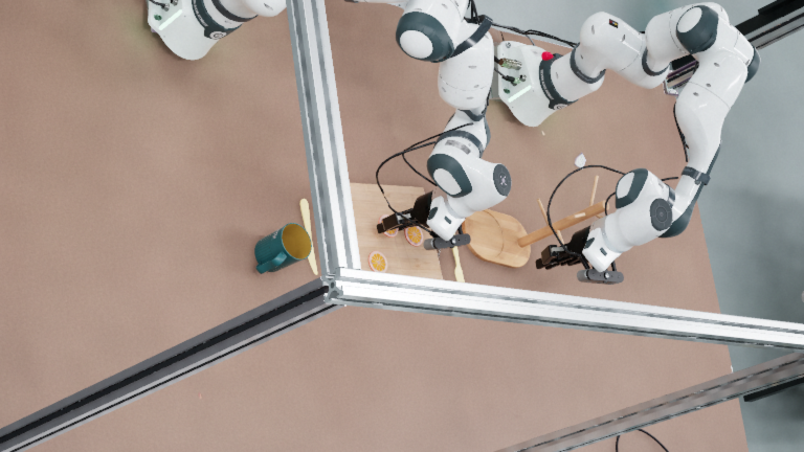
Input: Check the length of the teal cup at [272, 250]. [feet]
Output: Around 0.4 feet, longest side.
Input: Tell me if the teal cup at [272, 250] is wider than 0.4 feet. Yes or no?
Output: No.
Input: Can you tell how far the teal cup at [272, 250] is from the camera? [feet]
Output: Estimated at 13.2 feet.
